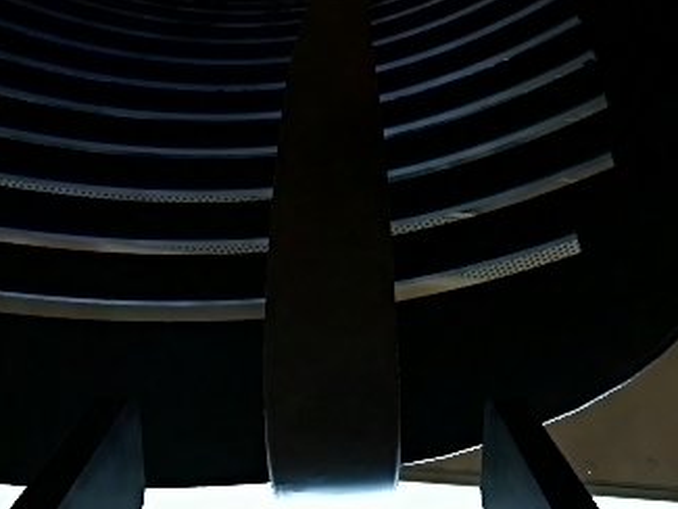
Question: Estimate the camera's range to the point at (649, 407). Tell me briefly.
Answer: Somewhere near 47.0 cm.

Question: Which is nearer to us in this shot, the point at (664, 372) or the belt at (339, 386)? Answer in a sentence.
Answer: The nearer one is the belt at (339, 386).

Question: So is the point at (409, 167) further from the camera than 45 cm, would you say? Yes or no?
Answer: no

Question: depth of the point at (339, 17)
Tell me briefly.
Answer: Approximately 27.8 cm.

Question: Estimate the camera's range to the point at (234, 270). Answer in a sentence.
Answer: I'd estimate 20.2 cm.

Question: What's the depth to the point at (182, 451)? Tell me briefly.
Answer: Roughly 17.8 cm from the viewpoint.

